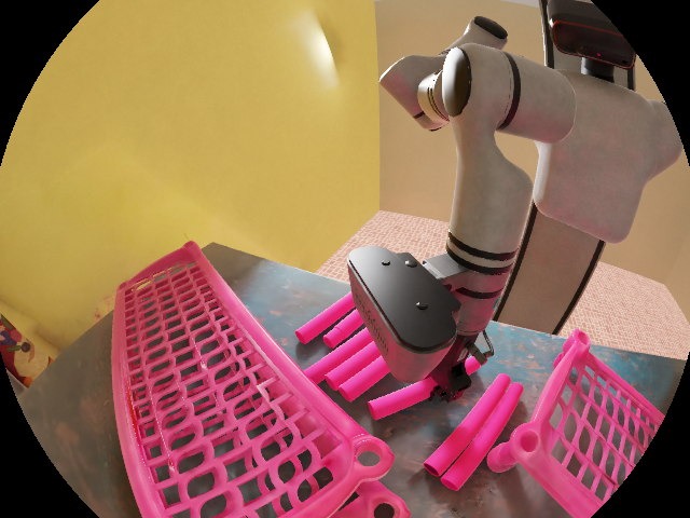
Input: Quick check: how far is the pink tube leg at (405,400) from the pink grid shelf at (352,477)? (Unit: centimeters)
Output: 13.3
Input: Quick check: how far is pixel (458,145) from pixel (574,130)? (Unit: centimeters)
Output: 31.2
Input: Quick check: how far is pixel (565,371) from pixel (417,307)? (Unit: centimeters)
Output: 27.3
Input: Quick check: how far is pixel (579,221) from pixel (523,209)? (Unit: centimeters)
Output: 31.1
